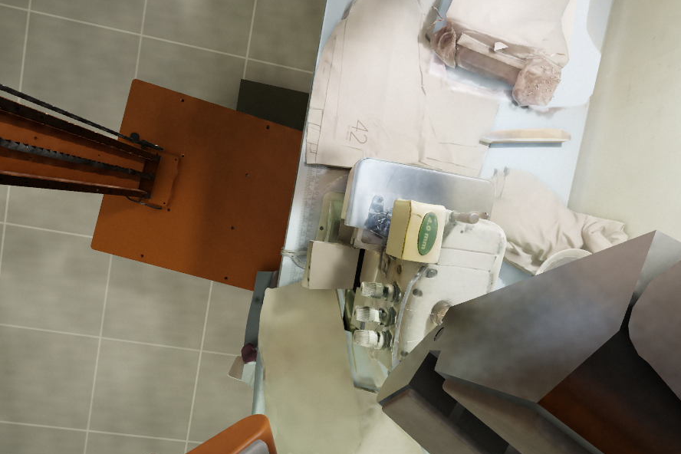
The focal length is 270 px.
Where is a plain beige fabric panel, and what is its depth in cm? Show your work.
Pixel: (310, 389)
Endpoints: (268, 392), (351, 377)
Apparent size = √((351 − 268)² + (392 − 377)²) = 84 px
True size ≈ 15.6 cm
Depth = focal length × true size ÷ apparent size = 270 × 15.6 ÷ 84 = 50.1 cm
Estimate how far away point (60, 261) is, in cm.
118.8
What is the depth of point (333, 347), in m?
0.506
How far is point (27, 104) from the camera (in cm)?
113.9
